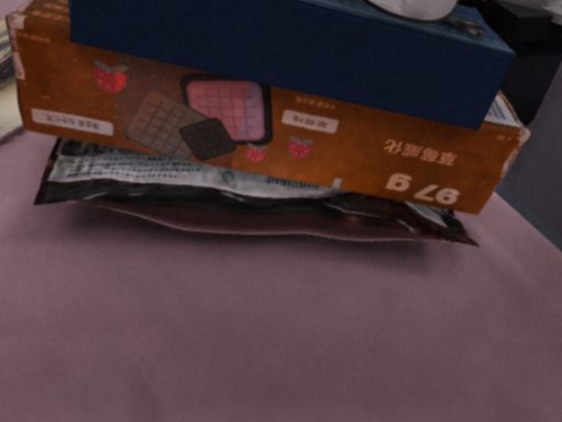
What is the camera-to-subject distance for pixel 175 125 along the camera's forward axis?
25.7cm

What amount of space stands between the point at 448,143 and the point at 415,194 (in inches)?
1.22

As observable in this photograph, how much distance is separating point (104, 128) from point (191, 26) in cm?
6.6

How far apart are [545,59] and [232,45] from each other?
1.635ft

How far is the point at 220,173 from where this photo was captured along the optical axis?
0.274 meters

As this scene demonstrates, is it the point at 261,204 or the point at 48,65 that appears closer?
the point at 48,65

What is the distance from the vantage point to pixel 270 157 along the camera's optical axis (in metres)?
0.267

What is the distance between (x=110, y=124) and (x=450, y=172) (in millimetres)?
149

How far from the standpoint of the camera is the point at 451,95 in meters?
0.236

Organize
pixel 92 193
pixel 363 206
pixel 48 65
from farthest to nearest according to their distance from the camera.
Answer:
pixel 363 206
pixel 92 193
pixel 48 65

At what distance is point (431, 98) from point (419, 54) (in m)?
0.020

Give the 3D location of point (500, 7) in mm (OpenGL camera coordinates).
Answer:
(205, 191, -548)

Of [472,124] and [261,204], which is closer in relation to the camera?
[472,124]

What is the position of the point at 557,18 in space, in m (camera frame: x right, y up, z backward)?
(0.260, 0.182, -0.548)

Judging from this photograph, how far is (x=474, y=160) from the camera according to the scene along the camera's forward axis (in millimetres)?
267

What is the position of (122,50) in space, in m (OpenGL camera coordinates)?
(-0.057, 0.058, -0.223)

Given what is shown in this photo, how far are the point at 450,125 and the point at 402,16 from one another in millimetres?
59

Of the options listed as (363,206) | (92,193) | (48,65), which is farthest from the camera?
(363,206)

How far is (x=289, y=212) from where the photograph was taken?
27.8cm

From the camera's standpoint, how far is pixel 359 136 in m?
0.259

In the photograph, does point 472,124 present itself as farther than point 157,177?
No

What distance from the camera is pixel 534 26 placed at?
1.795 ft

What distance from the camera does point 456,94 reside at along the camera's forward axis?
0.773 ft
